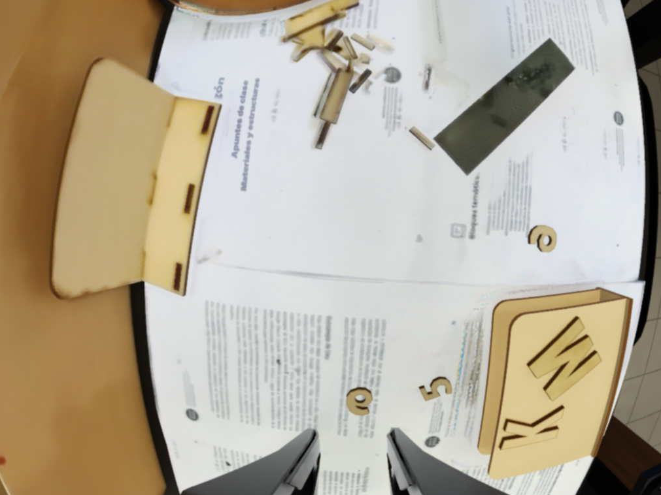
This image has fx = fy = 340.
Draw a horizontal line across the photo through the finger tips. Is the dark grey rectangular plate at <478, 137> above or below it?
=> above
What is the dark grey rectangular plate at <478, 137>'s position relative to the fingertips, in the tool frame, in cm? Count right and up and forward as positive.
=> (+6, +14, +3)
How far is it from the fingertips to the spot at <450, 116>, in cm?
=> 16
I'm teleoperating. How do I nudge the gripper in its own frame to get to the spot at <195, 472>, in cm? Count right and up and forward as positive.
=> (-11, -7, +3)
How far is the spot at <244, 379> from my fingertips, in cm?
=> 7
